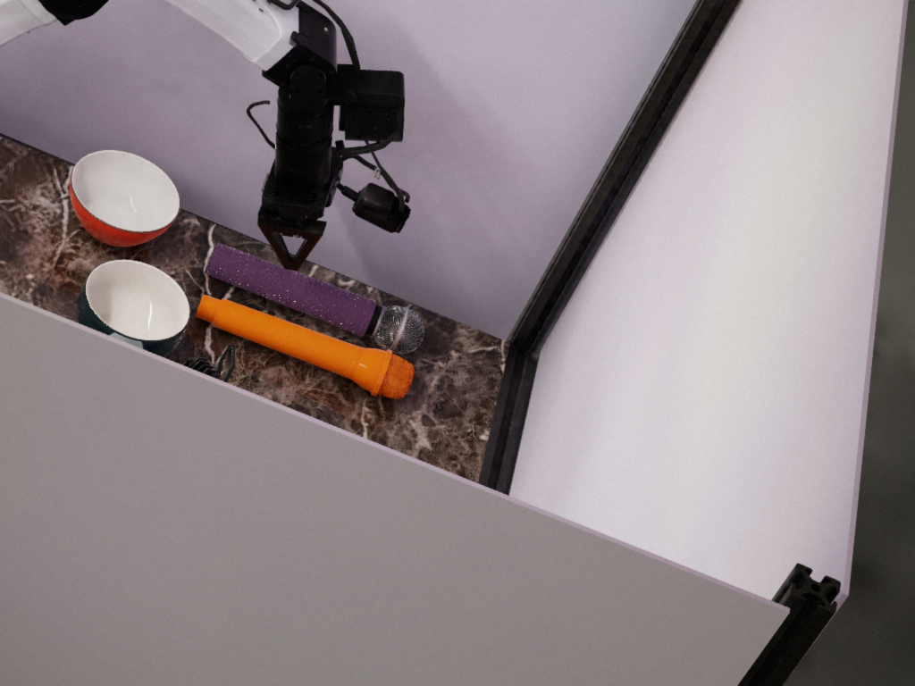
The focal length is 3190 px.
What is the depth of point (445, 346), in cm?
343.8
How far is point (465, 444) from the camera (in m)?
3.347
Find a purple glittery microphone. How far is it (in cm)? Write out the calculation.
Position in the image: (404, 330)
Opposite edges: (210, 258), (423, 338)
Size in pixels = sqrt((423 - 210)**2 + (338 - 258)**2) = 228 px
True size ~ 24.0 cm
Distance = focal length * true size / size in pixels = 3190 * 24.0 / 228 = 335.8 cm
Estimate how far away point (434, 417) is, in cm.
335.7
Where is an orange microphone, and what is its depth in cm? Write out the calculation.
Position in the image: (292, 339)
Opposite edges: (196, 311), (411, 382)
Size in pixels = sqrt((411 - 196)**2 + (382 - 311)**2) = 226 px
True size ~ 23.6 cm
Distance = focal length * true size / size in pixels = 3190 * 23.6 / 226 = 333.1 cm
